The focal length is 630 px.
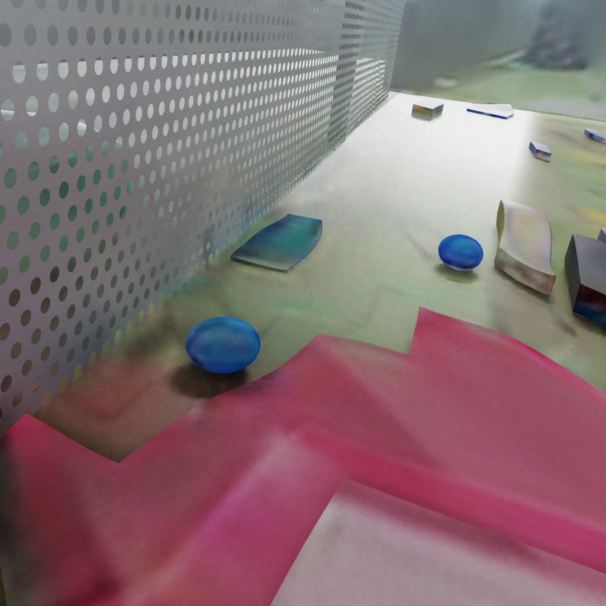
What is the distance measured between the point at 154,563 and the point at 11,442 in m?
0.061

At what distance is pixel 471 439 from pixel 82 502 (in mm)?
134

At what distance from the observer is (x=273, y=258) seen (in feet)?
1.294

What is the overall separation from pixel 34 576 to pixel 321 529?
72mm

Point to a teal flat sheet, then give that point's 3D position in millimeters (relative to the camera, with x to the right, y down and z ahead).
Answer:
[285, 239], at (-12, -43, 423)

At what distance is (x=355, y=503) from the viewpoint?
17.2cm

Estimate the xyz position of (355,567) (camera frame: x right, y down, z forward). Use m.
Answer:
(0.013, 0.065, 0.153)

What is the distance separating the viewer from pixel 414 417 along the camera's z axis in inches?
9.08

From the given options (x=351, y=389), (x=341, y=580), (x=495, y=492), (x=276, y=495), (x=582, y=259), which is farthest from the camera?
(x=582, y=259)

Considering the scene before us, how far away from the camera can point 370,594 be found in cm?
14.8

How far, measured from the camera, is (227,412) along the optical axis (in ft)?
0.711

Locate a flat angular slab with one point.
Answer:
(475, 108)

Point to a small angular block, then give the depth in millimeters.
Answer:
[428, 109], 1110 millimeters

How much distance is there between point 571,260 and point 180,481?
0.333 metres

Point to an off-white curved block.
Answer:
(528, 252)

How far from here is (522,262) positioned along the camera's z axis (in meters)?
0.411

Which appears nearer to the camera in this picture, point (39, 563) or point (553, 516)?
point (39, 563)

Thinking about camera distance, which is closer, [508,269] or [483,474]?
[483,474]

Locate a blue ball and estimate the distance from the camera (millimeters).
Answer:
(209, 339), 256 millimeters

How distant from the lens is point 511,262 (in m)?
0.419

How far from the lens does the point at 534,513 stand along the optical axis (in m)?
0.201

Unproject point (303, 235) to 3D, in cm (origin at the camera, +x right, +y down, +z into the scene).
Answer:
(0.0, -4.7, 43.8)
